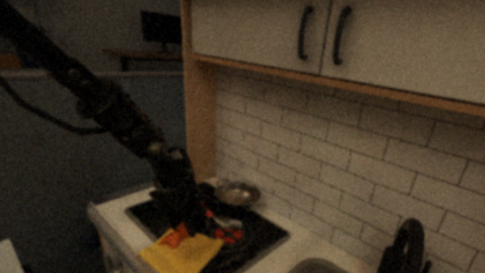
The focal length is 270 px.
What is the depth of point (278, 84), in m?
0.487
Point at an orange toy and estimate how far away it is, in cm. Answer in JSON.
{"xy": [177, 235], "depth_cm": 40.7}
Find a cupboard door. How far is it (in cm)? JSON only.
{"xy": [284, 33], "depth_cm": 37.9}
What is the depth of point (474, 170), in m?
0.329
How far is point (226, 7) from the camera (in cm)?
43.7
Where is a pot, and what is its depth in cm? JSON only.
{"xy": [228, 191], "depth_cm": 60.6}
